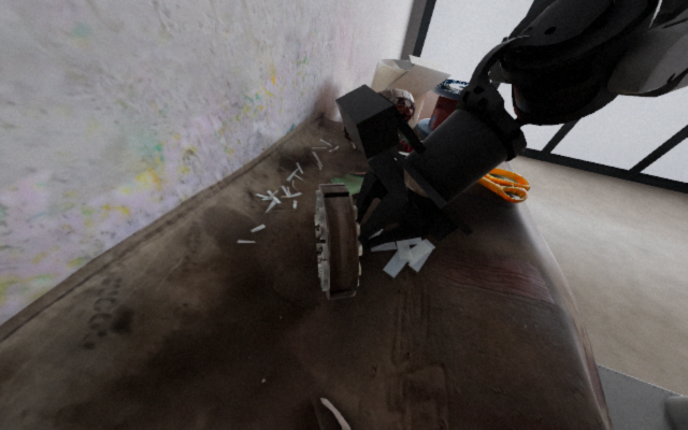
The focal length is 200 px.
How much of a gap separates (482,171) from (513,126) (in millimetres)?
34

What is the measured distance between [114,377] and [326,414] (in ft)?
0.478

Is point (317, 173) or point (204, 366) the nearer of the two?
point (204, 366)

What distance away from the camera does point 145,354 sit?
14.8 centimetres

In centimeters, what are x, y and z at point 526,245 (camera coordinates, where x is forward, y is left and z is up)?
(24.8, -22.3, -3.8)

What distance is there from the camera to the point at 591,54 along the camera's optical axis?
0.112 meters

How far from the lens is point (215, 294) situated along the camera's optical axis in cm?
18.1

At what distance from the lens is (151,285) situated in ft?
0.568

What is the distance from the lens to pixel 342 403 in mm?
139

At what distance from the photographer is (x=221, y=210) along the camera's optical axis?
236 mm

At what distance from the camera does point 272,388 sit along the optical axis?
141 millimetres

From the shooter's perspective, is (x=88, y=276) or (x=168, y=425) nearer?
(x=168, y=425)

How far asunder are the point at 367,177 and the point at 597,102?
6.49 inches

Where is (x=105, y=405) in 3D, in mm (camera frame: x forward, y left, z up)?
(129, 151, -121)

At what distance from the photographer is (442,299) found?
196 millimetres

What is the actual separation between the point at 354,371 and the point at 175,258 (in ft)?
0.615

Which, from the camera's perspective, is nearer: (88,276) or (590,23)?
(590,23)
